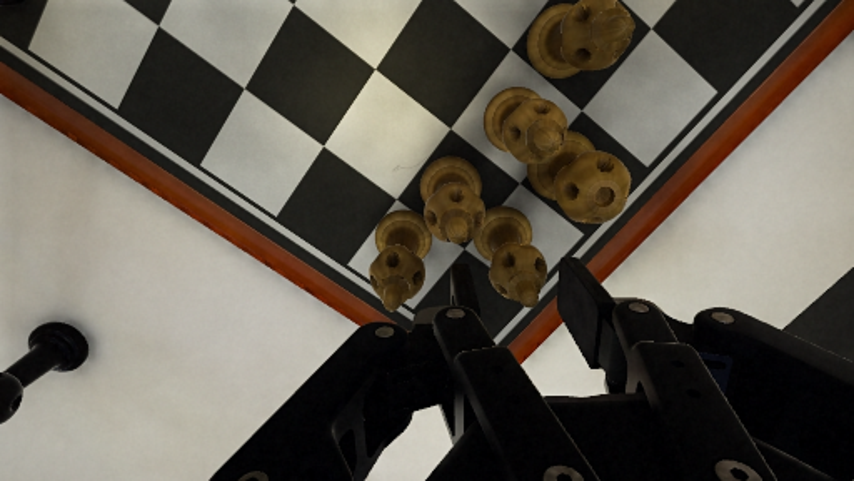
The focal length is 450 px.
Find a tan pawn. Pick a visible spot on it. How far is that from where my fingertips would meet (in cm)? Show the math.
Where the fingertips would meet: pixel (512, 283), depth ~ 16.6 cm
Tan pawn: pixel (501, 237), depth ~ 19.2 cm
Ahead = object depth - fingertip depth = 19.2 - 16.6 = 2.6 cm
Right of the fingertips ~ 0.0 cm
Down from the fingertips ~ -1.7 cm
Straight-line distance = sqrt(ahead**2 + right**2 + down**2) = sqrt(2.6**2 + 0.0**2 + (-1.7)**2) = 3.1 cm
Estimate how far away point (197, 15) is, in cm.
18.3
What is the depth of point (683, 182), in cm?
20.3
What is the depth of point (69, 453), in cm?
27.9
